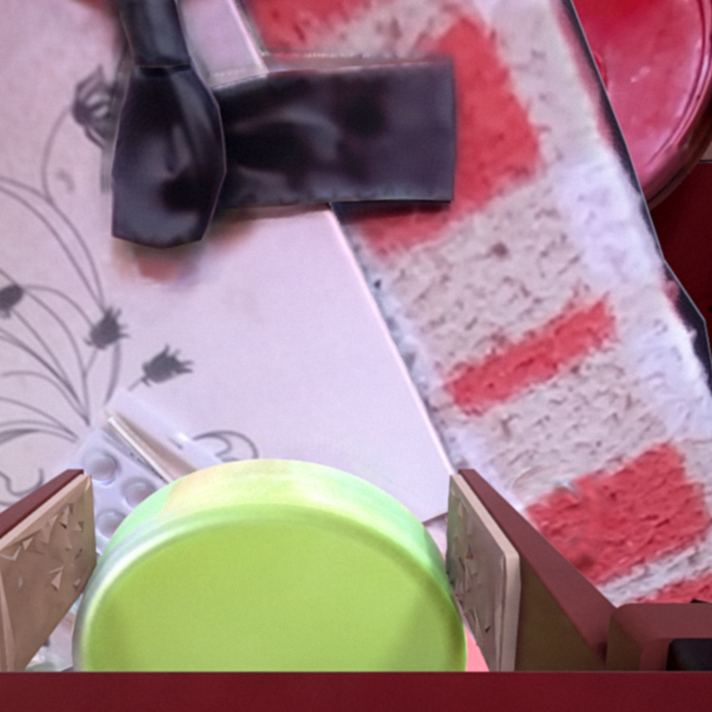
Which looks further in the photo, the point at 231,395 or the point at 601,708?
the point at 231,395

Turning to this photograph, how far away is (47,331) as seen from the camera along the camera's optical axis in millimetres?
247

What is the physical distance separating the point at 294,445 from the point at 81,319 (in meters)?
0.105

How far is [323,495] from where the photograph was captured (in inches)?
4.58

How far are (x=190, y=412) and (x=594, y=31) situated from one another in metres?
0.565

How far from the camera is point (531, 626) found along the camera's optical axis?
8.4 cm

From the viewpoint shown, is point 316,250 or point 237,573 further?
point 316,250

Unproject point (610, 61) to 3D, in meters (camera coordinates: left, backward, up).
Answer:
(-0.245, -0.616, 0.285)

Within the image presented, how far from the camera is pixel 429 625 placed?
0.123m

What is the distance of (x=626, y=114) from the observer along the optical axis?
0.635 m

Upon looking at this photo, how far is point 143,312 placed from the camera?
0.246m

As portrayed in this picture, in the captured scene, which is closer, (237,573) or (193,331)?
(237,573)

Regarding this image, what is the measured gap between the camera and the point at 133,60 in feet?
0.711

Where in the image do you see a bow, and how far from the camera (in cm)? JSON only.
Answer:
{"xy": [164, 129], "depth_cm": 21.4}

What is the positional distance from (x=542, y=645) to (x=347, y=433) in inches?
7.55

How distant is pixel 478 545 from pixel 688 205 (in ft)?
2.610

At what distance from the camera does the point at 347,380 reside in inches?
10.28

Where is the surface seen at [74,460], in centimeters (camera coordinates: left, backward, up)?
(12.7, -26.4, -4.7)
